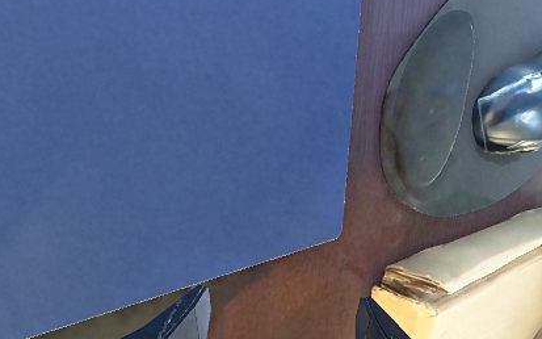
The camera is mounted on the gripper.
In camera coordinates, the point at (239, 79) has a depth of 24 cm.
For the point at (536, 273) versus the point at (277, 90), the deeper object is the point at (536, 273).
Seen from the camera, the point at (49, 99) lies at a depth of 20 cm.
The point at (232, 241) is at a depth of 27 cm.
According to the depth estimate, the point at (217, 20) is 23 cm from the camera.
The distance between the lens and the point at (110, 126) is 22 cm.
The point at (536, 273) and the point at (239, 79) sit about 30 cm from each other.
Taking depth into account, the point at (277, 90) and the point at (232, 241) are 8 cm apart.
